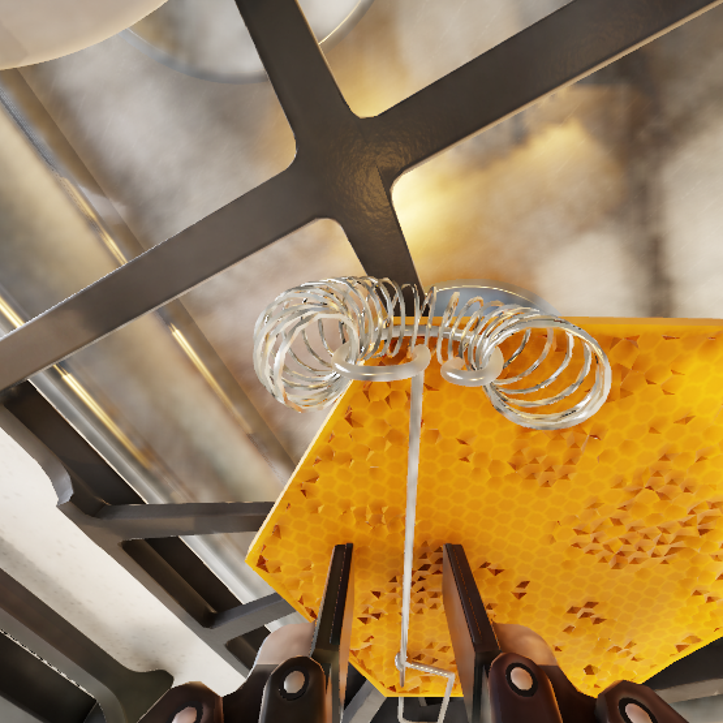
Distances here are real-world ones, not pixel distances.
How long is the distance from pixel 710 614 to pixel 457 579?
0.352ft

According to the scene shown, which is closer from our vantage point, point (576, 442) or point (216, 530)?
point (576, 442)

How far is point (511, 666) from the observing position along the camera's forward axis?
6.7 cm

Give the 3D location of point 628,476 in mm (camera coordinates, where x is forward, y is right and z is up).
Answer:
(94, 79, -34)

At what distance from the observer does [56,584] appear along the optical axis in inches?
8.59

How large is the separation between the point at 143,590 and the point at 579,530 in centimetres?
24.6

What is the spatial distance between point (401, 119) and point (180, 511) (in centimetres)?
14.0

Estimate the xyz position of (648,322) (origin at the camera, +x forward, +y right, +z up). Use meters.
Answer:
(0.077, 0.070, 0.010)

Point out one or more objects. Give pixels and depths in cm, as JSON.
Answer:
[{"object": "coiled wire utensil", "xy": [313, 335], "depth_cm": 5.3}]

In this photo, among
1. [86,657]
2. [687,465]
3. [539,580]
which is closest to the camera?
[687,465]

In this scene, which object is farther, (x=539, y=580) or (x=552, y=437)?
(x=539, y=580)

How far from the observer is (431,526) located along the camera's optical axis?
109 mm

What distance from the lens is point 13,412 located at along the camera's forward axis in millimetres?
125

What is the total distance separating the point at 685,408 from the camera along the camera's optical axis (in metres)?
0.083

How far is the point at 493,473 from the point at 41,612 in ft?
0.869

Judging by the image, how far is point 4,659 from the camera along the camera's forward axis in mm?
224

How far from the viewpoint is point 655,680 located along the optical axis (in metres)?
0.144

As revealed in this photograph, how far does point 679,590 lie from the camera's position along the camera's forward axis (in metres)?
0.112
